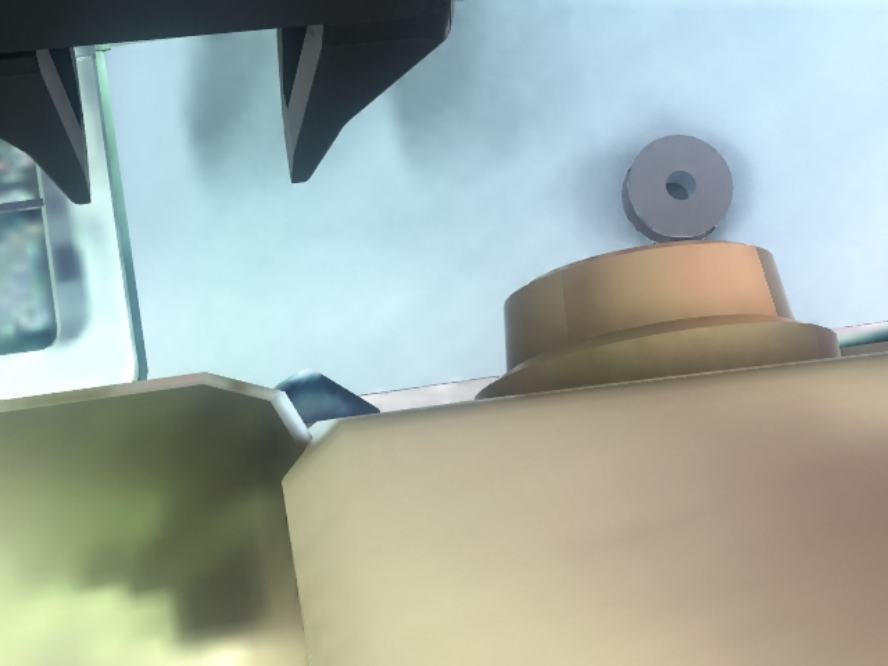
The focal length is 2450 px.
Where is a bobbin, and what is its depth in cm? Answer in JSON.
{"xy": [711, 189], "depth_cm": 47.4}
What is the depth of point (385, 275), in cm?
47.4
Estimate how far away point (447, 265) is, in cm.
47.6
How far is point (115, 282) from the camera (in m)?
0.466
